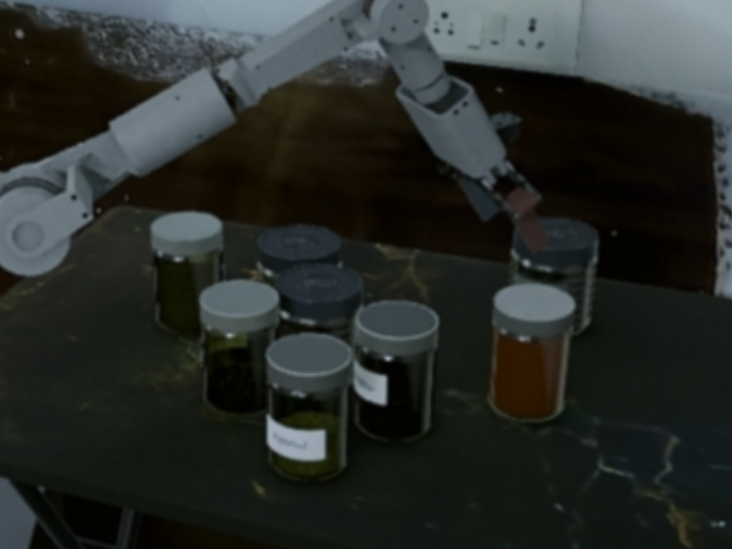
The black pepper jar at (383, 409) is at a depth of 1.4 m.
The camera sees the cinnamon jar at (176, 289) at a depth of 1.5 m.
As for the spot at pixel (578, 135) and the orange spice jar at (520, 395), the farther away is the spot at pixel (578, 135).
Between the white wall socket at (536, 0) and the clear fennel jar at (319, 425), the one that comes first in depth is the clear fennel jar.
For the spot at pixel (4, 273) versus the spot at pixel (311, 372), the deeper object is the spot at pixel (4, 273).
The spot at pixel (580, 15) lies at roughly 1.8 m from the camera.
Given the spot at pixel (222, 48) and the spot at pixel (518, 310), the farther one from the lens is the spot at pixel (222, 48).
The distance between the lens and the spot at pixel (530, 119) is 1.8 m.
